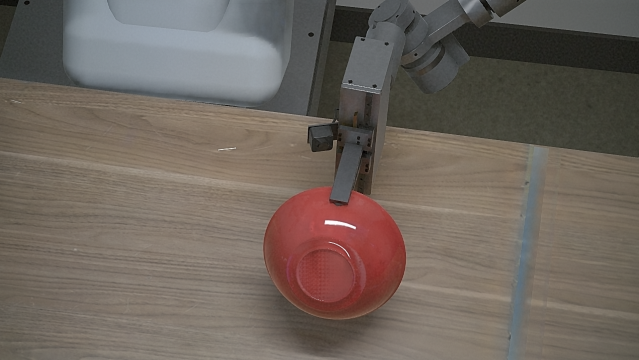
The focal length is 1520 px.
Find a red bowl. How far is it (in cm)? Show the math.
Location: (328, 240)
Edges: (284, 202), (384, 303)
Size in the image = sqrt((384 - 284)^2 + (303 - 202)^2) = 142 px
Real size: about 15.5 cm
Depth = focal length * real size / size in the image = 1520 * 15.5 / 142 = 165.9 cm
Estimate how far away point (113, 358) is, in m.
1.683
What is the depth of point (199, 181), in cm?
181.3
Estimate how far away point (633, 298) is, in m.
1.728
